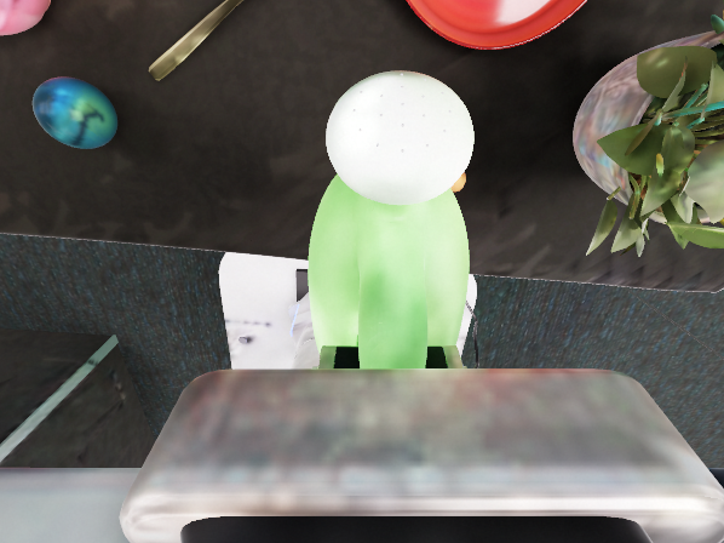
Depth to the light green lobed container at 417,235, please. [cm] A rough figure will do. 11
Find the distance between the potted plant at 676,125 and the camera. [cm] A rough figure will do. 21
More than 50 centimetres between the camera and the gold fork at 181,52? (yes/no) No.
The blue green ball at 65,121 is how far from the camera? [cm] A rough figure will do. 32
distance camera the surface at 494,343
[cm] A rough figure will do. 121
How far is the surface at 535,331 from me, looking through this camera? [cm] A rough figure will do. 117
